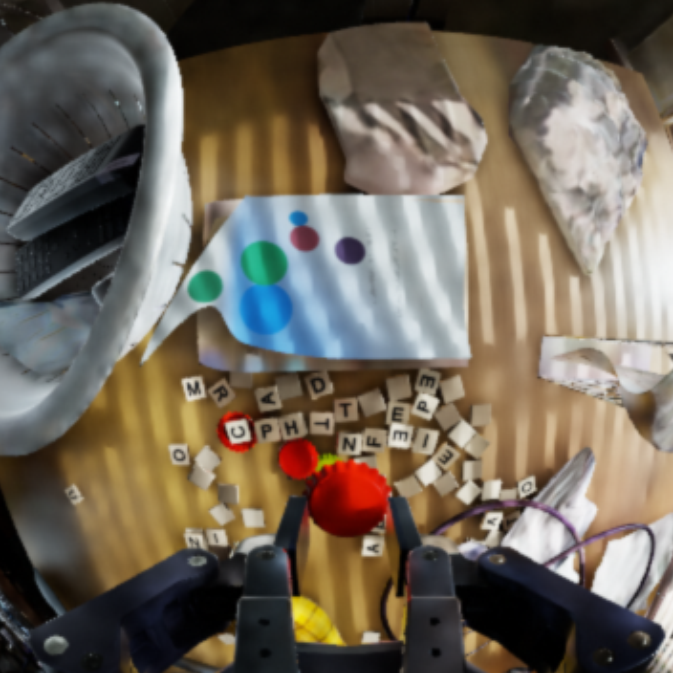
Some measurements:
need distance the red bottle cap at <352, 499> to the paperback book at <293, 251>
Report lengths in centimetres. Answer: 17.7 cm
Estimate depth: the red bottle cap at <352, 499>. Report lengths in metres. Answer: 0.124 m
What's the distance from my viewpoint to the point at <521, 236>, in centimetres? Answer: 27.3 cm
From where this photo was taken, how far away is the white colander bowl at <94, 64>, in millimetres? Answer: 145 mm
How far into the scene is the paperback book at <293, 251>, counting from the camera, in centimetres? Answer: 24.8 cm
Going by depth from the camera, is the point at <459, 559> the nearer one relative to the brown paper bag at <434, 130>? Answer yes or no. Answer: yes
